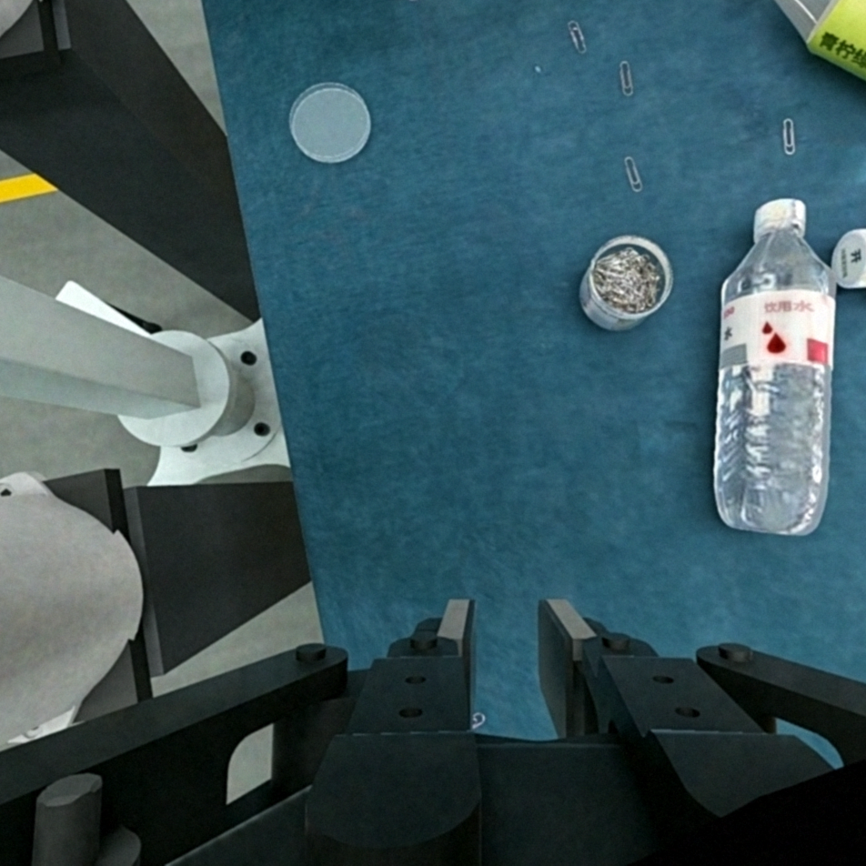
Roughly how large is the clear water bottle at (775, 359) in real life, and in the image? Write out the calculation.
Real size ≈ 20.6 cm
Edge pixels: (768, 532), (782, 228)
Apparent size = √((782 - 768)² + (532 - 228)²) = 304 px
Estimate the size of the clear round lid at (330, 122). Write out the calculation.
Real size ≈ 6.5 cm
Edge pixels: (316, 85), (344, 160)
Apparent size = √((344 - 316)² + (160 - 85)²) = 80 px
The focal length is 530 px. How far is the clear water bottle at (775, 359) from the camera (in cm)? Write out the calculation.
Depth = focal length · real size / apparent size = 530 · 20.6 / 304 = 35.9 cm
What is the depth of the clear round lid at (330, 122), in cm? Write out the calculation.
Depth = focal length · real size / apparent size = 530 · 6.5 / 80 = 43.1 cm
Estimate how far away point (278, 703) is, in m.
0.074
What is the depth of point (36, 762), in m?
0.054
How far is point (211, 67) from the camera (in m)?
1.212
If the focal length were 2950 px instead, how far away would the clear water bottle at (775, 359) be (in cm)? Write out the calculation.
Depth = focal length · real size / apparent size = 2950 · 20.6 / 304 = 199.9 cm
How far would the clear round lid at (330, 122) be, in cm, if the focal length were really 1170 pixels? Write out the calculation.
Depth = focal length · real size / apparent size = 1170 · 6.5 / 80 = 95.1 cm
